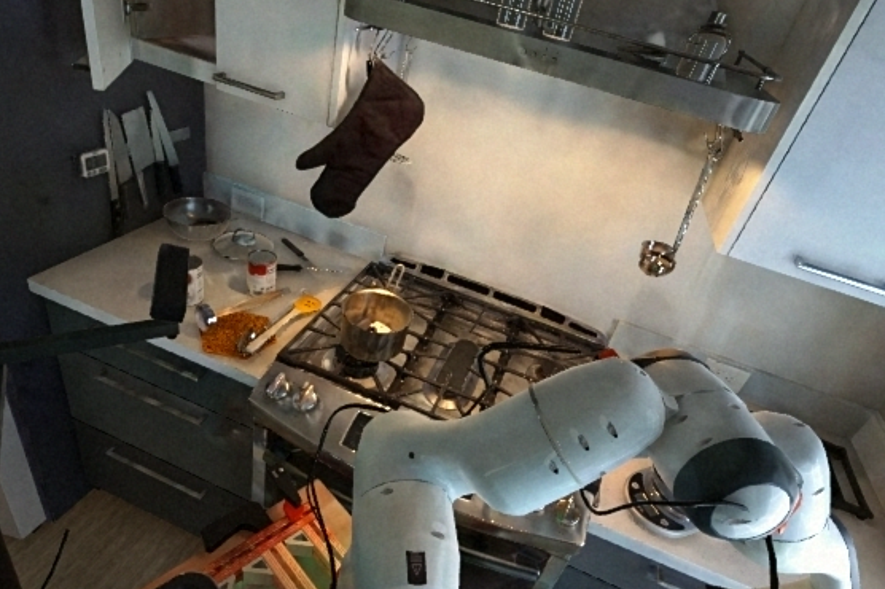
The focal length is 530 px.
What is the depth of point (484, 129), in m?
1.437
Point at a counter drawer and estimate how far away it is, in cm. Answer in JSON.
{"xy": [226, 454], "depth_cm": 143.3}
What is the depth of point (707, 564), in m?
1.048
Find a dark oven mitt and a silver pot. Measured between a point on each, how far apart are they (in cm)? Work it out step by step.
Dark oven mitt: pixel (347, 174), depth ≈ 124.5 cm
Silver pot: pixel (395, 312), depth ≈ 134.8 cm
Difference across the image ≈ 34.7 cm
Depth difference = 134.8 - 124.5 = 10.3 cm
Straight-line distance = √(difference across the image² + depth difference²) = √(34.7² + 10.3²) = 36.2 cm
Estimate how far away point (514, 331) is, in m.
1.544
